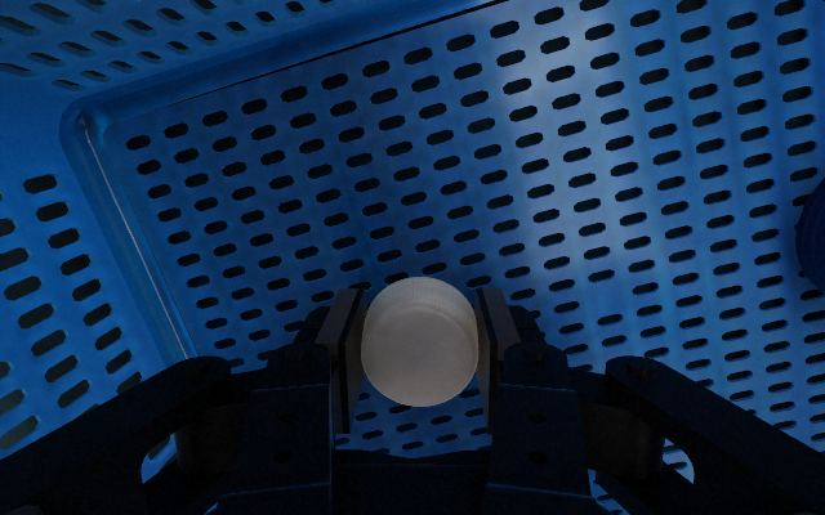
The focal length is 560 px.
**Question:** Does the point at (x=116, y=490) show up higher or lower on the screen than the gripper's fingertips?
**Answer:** lower

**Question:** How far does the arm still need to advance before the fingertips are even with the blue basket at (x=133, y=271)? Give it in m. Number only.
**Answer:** 0.023

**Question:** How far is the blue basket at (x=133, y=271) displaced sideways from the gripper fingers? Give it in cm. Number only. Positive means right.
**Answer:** -8.8

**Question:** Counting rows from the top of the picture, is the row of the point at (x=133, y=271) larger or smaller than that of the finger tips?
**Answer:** smaller

